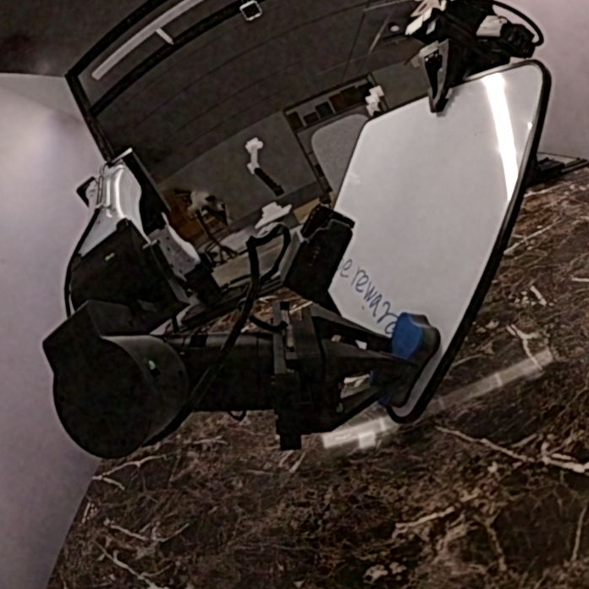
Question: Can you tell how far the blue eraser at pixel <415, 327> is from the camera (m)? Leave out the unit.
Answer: 0.201

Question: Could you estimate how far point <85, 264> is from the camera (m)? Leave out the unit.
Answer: 0.202

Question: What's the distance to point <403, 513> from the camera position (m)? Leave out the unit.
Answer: 0.168

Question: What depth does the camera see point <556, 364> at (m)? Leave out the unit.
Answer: 0.191

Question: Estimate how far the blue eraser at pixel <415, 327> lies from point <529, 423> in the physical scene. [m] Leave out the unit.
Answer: 0.123

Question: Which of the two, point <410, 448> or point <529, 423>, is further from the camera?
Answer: point <410, 448>

